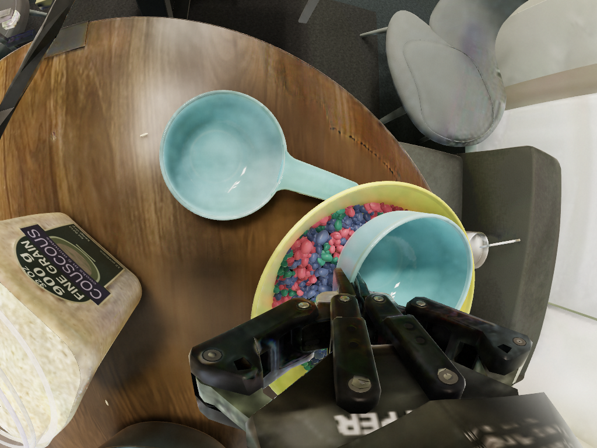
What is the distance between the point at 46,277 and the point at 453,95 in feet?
4.288

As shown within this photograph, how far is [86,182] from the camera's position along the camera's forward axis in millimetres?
180

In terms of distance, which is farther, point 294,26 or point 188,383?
point 294,26

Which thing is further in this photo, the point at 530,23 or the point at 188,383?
the point at 530,23

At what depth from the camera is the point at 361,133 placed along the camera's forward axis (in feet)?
0.766

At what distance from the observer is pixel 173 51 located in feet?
0.610

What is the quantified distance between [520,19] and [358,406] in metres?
1.985

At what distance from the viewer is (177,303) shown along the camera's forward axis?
209mm

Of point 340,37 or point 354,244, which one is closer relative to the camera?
point 354,244

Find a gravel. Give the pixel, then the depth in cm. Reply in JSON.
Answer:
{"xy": [315, 255], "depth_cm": 19.7}

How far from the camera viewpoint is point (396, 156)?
245 mm

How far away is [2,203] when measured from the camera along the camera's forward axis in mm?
157

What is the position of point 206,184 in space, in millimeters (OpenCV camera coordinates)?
(-65, -28, 199)

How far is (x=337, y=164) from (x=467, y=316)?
0.159m

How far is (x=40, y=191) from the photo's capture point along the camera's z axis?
0.168 metres

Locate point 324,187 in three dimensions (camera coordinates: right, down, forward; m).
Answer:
(0.019, -0.027, 0.211)

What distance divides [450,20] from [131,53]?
4.356ft

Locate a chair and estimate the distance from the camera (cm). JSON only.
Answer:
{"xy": [466, 77], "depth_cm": 100.4}

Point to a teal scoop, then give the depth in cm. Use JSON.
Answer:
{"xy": [239, 152], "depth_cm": 20.6}

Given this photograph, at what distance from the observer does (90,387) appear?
0.192 meters
